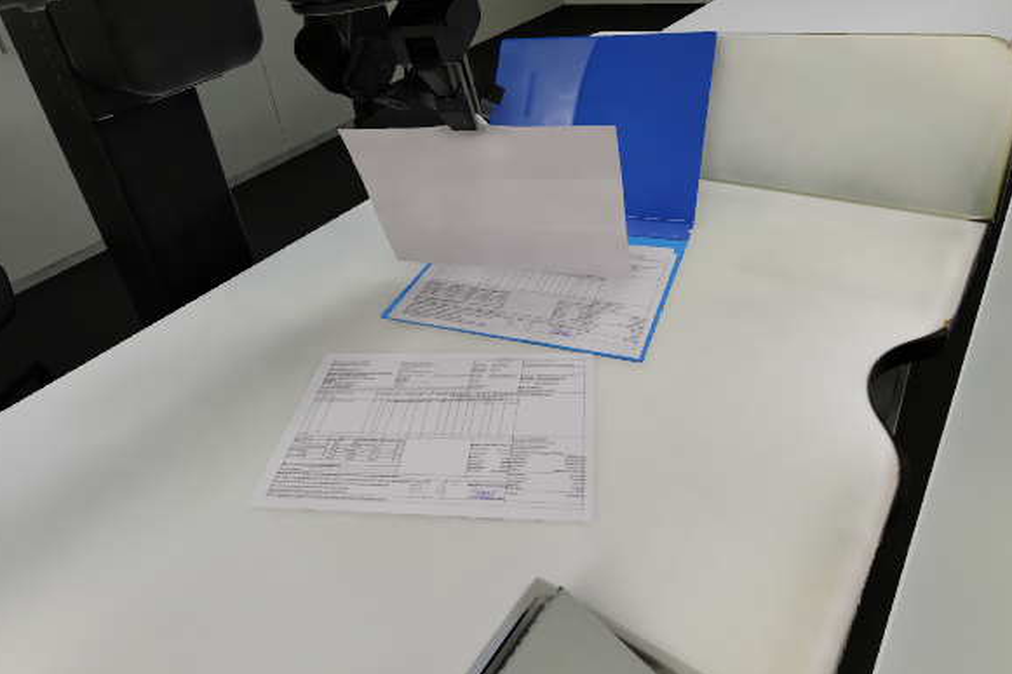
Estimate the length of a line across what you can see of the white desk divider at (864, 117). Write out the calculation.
Real span ≈ 21.3 cm
Endpoints: (851, 198), (878, 33)
Apparent span = √((878 - 851)² + (198 - 33)²) = 167 px
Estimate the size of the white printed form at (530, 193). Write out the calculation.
Real span ≈ 29.4 cm
Endpoints: (364, 181), (623, 201)
Apparent span = √((623 - 364)² + (201 - 181)²) = 260 px
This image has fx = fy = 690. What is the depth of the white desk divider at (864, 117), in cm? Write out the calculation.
Distance from the camera = focal length · real span / apparent span = 690 · 21.3 / 167 = 88.0 cm
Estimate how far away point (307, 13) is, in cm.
46.0
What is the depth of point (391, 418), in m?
0.665
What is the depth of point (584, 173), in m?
0.681
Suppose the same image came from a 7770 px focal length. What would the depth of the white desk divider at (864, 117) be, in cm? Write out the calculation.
Distance from the camera = focal length · real span / apparent span = 7770 · 21.3 / 167 = 991.0 cm
